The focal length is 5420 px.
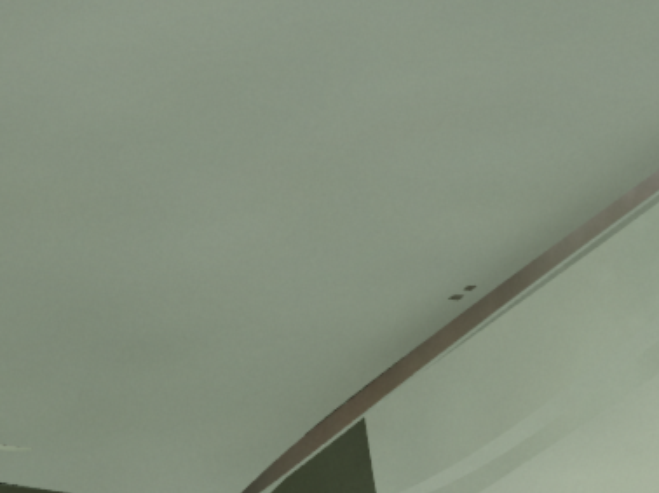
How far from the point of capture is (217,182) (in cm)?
404.4

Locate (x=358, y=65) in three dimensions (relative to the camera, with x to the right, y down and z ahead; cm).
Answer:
(2.1, -13.0, 388.2)

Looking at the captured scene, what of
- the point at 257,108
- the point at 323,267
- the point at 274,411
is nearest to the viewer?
the point at 257,108

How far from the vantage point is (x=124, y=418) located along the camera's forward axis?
4480mm

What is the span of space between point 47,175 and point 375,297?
1.360 feet

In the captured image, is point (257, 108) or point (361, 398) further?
point (361, 398)

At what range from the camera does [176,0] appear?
3742mm

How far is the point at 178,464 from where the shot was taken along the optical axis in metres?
4.584

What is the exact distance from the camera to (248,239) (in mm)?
4159

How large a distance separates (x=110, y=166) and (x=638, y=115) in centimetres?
40.0

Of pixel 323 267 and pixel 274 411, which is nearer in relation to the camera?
pixel 323 267

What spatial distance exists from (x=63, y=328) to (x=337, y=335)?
0.781 feet

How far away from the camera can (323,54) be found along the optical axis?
385.7 centimetres

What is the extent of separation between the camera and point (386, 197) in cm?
412.1

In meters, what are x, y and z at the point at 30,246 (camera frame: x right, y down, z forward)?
(-0.227, 0.000, 4.114)

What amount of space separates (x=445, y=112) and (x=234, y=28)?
0.249 m

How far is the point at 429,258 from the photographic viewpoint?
4.254 metres

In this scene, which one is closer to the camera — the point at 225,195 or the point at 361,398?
the point at 225,195

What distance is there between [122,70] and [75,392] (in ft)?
2.069

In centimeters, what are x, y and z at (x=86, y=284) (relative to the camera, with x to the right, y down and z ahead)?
(-18.8, 3.0, 419.9)

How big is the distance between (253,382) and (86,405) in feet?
0.454

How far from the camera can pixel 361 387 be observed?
4501 millimetres

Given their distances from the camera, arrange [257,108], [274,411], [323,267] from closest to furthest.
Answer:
[257,108], [323,267], [274,411]
